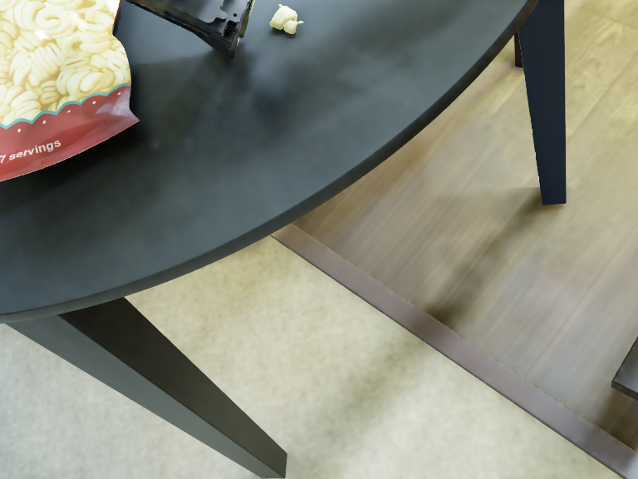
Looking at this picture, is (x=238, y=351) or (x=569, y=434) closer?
(x=569, y=434)

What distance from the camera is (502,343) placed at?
4.102 ft

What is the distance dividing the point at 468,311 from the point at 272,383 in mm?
360

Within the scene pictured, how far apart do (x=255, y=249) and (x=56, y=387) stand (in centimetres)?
45.1

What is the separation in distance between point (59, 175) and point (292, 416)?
759 millimetres

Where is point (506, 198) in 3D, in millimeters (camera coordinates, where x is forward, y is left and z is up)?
(1375, -340, 75)

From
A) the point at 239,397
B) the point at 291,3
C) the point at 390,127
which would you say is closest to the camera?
the point at 390,127

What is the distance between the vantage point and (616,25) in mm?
1489

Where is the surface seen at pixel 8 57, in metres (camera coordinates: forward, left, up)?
(0.637, 0.256, 0.150)

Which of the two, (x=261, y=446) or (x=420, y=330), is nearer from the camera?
(x=261, y=446)

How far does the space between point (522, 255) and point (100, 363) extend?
78.9 centimetres

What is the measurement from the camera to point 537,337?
124.0 centimetres

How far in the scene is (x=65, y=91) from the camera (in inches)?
24.92

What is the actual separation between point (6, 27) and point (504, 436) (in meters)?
0.904

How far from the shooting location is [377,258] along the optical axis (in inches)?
54.68

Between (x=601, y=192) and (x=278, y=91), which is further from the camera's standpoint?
(x=601, y=192)

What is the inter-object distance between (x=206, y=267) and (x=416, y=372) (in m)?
0.466

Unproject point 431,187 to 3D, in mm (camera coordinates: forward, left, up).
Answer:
(1429, -212, 98)

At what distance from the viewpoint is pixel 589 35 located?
1.496m

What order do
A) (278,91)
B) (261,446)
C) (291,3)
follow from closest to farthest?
(278,91)
(291,3)
(261,446)

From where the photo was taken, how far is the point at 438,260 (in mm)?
1353

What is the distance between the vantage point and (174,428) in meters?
1.335

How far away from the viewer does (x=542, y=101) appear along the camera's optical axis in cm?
109.0
